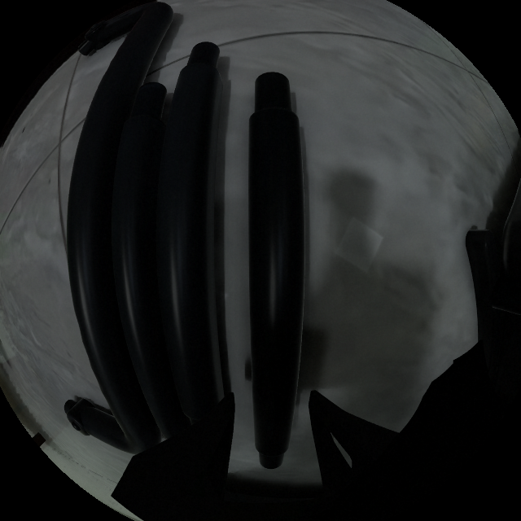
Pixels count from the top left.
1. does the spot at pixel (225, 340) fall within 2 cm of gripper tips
No
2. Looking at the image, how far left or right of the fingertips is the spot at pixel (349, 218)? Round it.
5 cm right
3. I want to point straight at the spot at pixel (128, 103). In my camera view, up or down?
Up
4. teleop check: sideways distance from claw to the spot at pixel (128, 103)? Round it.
10 cm left
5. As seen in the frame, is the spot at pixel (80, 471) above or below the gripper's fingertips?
Below
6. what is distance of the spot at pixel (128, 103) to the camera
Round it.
9 cm
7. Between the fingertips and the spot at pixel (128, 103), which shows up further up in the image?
The spot at pixel (128, 103)
